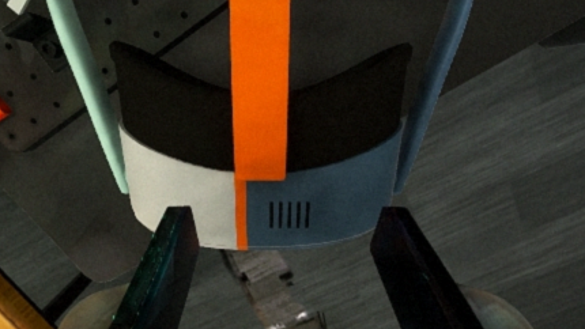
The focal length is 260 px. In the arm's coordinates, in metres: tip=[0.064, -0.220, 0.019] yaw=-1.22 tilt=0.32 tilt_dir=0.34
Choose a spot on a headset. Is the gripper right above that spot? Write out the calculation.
Headset: pixel (257, 184)
Spot straight below the gripper: (279, 177)
Gap right in the image: about -0.011 m
Gap up in the image: about -0.007 m
Image right, in the arm's axes = (cos(yaw), sin(yaw)) = (cos(-1.22), sin(-1.22)) = (0.344, -0.939)
Image up, in the arm's axes = (-sin(yaw), cos(yaw)) = (0.939, 0.344)
Move = gap right * image right + gap up * image up = -0.011 * (0.344, -0.939) + (-0.007) * (0.939, 0.344) = (-0.010, 0.008) m
Goal = tip + move = (0.064, -0.220) + (-0.010, 0.008) = (0.054, -0.212) m
Length of the move = sqrt((-0.010)^2 + 0.008^2) = 0.013 m
Lined up (within 0.02 m)? 0.013 < 0.02, so yes
